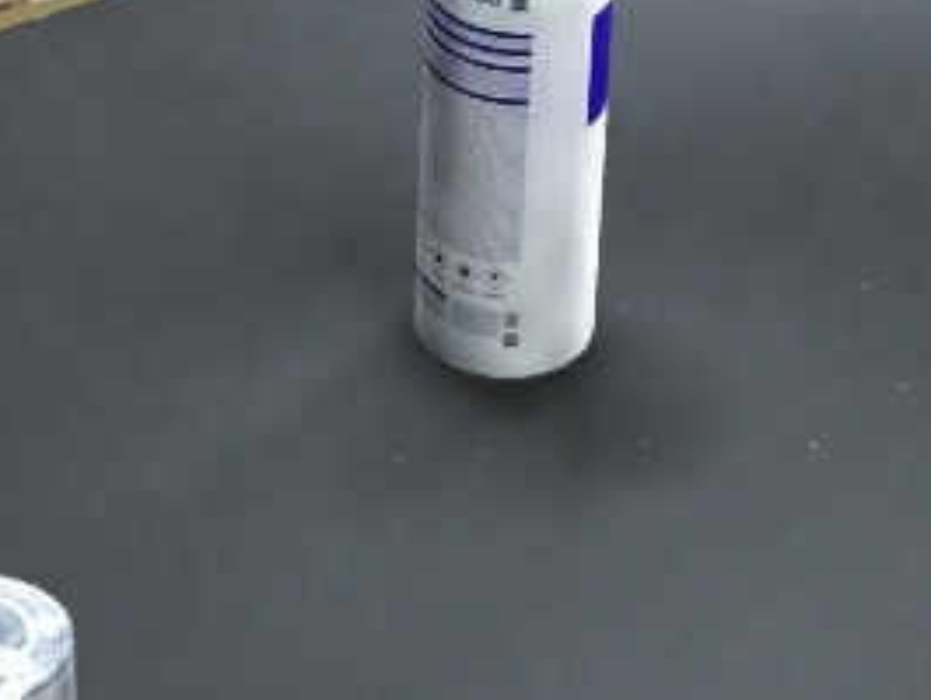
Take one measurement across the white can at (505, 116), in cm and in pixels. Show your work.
True size ≈ 5.9 cm
Opposite edges: (423, 113), (604, 120)
Size in the image = √((604 − 423)² + (120 − 113)²) = 181 px
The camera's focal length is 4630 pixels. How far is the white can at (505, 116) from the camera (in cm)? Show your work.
Depth = focal length × true size / size in the image = 4630 × 5.9 / 181 = 150.9 cm
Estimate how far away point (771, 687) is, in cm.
142.5
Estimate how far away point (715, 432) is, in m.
1.53
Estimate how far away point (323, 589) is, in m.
1.45
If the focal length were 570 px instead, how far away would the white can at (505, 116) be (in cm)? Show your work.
Depth = focal length × true size / size in the image = 570 × 5.9 / 181 = 18.6 cm
